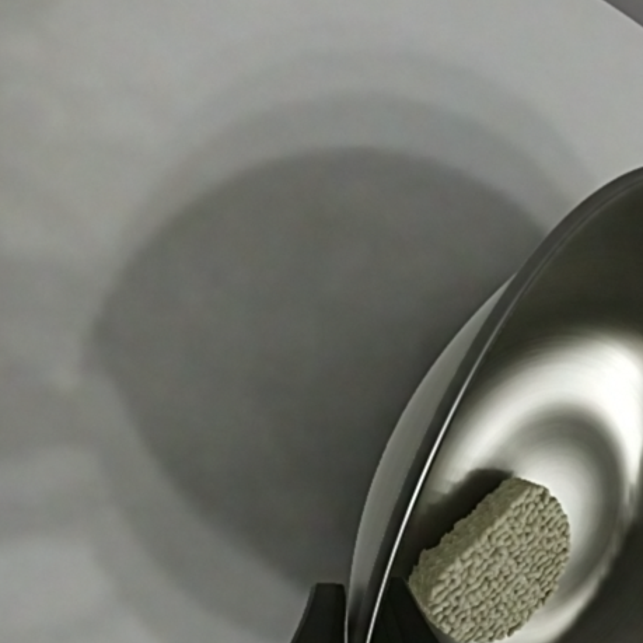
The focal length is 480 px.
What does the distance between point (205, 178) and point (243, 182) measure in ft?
0.044

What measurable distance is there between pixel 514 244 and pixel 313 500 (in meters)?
0.128

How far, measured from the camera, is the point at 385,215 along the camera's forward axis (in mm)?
175

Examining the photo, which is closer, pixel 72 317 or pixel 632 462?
pixel 72 317

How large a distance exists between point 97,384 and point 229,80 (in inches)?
4.77

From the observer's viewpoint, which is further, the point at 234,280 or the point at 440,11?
the point at 440,11

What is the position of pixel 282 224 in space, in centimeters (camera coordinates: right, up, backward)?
(-1.4, 3.4, -16.6)

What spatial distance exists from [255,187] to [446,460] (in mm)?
116

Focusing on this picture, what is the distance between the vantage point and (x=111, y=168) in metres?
0.156

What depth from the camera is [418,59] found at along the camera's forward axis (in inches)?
7.34

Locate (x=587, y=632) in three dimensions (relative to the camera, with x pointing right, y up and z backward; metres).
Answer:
(0.119, -0.136, -0.159)

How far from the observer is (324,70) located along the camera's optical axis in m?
0.176

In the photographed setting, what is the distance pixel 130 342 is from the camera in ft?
0.498

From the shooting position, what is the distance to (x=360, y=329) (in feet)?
0.553

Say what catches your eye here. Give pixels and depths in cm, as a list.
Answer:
- rice (475,601): 13.5 cm

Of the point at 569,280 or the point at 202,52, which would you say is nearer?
the point at 569,280

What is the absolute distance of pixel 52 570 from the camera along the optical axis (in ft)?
0.448

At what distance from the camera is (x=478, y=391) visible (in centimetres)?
16.0
